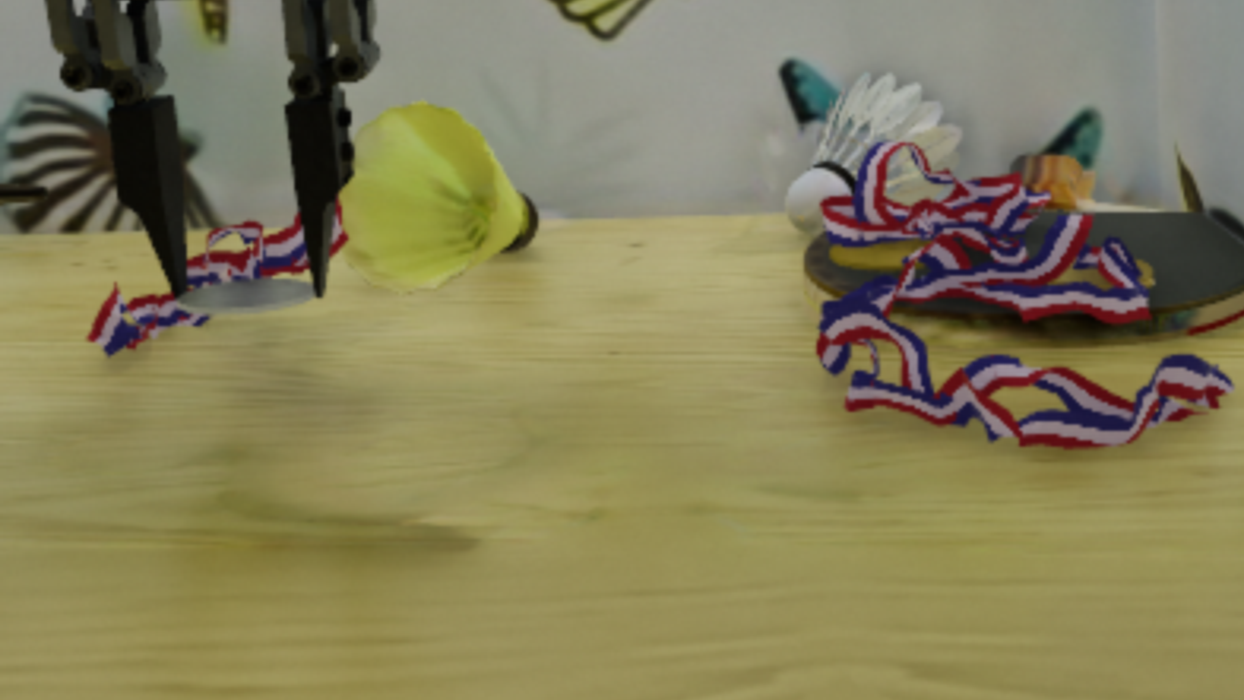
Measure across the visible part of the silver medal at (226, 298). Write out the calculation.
Actual size ≈ 3.8 cm
Edge pixels: (177, 303), (313, 290)
Apparent size = sqrt((313 - 177)^2 + (303 - 290)^2) = 137 px
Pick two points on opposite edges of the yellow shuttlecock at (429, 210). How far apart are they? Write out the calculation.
Actual size ≈ 6.6 cm
Edge pixels: (383, 114), (460, 275)
Apparent size = sqrt((460 - 383)^2 + (275 - 114)^2) = 178 px
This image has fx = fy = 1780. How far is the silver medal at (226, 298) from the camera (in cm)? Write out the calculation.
Distance = focal length * actual size / apparent size = 1780 * 3.8 / 137 = 49.4 cm
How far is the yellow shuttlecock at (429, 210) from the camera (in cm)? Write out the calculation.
Distance = focal length * actual size / apparent size = 1780 * 6.6 / 178 = 66.0 cm
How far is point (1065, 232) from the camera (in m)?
0.558
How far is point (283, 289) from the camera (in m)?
0.526
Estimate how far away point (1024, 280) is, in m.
0.562
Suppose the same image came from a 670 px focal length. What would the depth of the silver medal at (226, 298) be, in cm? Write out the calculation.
Distance = focal length * actual size / apparent size = 670 * 3.8 / 137 = 18.6 cm
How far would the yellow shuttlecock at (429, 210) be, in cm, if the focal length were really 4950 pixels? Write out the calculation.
Distance = focal length * actual size / apparent size = 4950 * 6.6 / 178 = 183.5 cm
